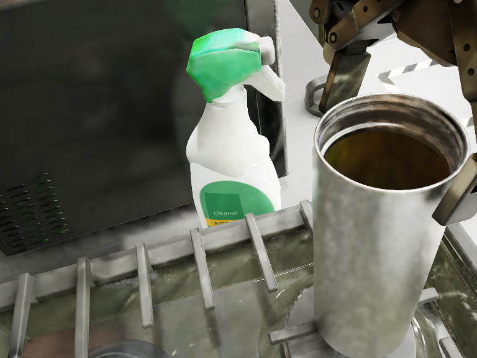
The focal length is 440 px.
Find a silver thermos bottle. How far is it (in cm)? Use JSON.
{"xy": [381, 228], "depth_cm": 21.2}
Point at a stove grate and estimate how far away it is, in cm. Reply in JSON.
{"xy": [46, 286], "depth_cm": 44.0}
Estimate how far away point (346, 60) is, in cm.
23.3
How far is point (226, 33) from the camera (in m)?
0.354
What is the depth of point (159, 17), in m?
0.384
